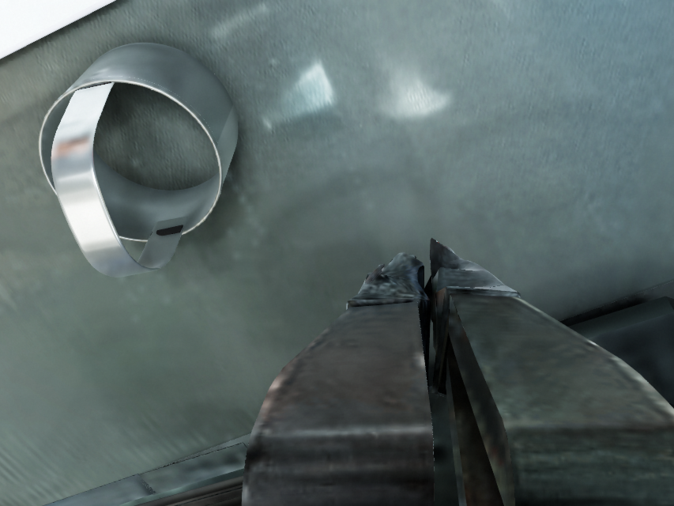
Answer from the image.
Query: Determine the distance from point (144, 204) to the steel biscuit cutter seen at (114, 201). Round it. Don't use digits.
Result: one centimetre
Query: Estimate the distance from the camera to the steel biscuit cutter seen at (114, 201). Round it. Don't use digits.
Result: twenty-four centimetres
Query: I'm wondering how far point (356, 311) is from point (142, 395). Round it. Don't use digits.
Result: twenty-three centimetres
